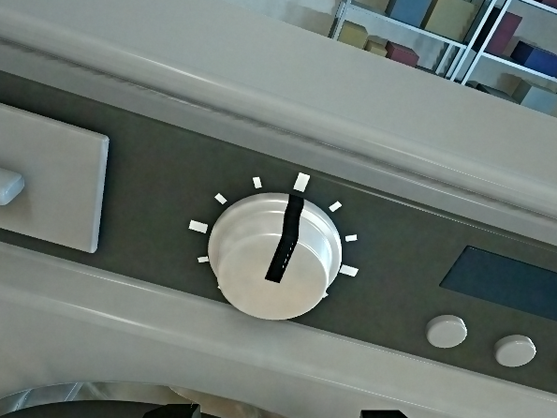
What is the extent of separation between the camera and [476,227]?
0.162 metres

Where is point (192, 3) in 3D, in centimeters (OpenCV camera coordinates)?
(-4.2, -10.0, 22.3)

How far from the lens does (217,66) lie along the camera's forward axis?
150 mm

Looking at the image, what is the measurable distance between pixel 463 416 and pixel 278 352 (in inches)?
3.45

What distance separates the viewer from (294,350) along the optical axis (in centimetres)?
18.9

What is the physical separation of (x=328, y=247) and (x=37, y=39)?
0.374 ft

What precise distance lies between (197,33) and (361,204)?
93mm

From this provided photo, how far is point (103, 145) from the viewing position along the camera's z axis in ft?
0.484

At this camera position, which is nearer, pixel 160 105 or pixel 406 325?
pixel 160 105

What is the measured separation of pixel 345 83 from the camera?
0.608ft

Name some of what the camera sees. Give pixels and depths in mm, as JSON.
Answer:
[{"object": "washing machine dial", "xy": [289, 236], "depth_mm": 145}, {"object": "washing machine soap drawer", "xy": [38, 199], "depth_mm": 159}]

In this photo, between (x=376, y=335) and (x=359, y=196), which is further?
(x=376, y=335)

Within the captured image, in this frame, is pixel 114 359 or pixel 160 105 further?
pixel 114 359

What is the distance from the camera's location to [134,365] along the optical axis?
0.187m

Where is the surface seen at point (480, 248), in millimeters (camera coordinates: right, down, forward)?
(75, 15, 166)

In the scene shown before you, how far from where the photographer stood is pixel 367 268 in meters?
0.173

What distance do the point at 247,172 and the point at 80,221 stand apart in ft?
0.214

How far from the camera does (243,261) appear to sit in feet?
0.494
